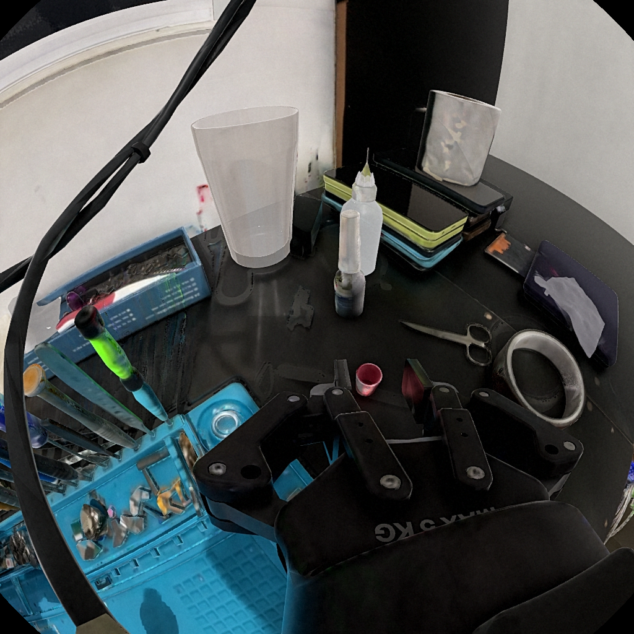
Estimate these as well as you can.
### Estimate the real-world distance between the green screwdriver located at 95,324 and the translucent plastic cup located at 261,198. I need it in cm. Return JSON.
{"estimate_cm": 16.2}

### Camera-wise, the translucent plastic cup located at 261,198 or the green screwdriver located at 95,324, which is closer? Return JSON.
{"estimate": "green screwdriver"}

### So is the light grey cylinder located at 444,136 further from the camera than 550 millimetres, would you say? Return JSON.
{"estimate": false}

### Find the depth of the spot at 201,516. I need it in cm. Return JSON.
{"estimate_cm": 12.8}

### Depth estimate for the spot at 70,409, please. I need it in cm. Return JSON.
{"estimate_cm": 9.2}

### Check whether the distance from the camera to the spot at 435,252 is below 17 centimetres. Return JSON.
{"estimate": false}

